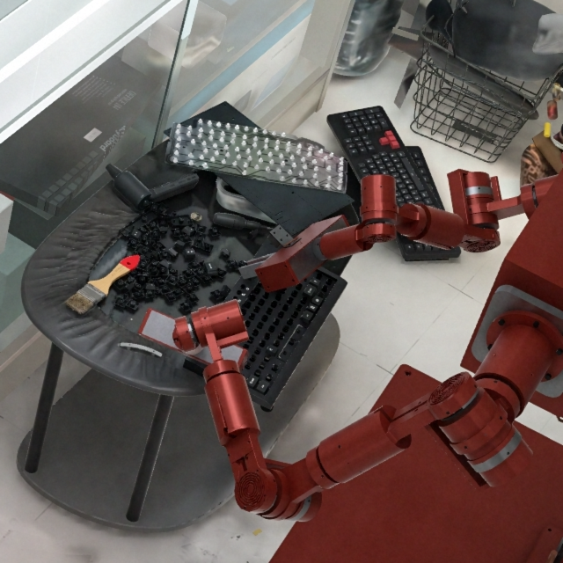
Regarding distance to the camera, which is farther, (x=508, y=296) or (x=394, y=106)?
(x=394, y=106)

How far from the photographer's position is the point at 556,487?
144.07 inches

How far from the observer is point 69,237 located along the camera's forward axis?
3.552 m

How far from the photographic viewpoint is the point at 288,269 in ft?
11.007

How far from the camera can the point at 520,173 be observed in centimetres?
456.6

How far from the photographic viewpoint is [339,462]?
291.2cm

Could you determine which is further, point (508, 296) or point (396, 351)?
point (396, 351)

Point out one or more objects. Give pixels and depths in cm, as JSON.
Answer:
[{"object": "black keyboard bottom case", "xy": [274, 201], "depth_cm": 365.7}, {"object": "black wire basket", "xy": [497, 89], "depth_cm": 454.9}]

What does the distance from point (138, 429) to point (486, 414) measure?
114.1cm

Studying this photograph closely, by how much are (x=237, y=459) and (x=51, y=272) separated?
641 mm

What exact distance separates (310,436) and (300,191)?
52.5 centimetres

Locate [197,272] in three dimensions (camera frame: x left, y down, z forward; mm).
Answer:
(140, -15, 3558)

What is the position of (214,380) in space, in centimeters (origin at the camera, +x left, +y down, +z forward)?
(9.5, 14.0, 302.9)

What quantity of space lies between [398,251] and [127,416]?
80.1cm

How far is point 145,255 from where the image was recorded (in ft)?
11.680

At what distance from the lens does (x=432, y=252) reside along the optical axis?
4.354 metres

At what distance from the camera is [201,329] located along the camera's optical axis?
120.91 inches

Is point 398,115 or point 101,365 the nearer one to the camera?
point 101,365
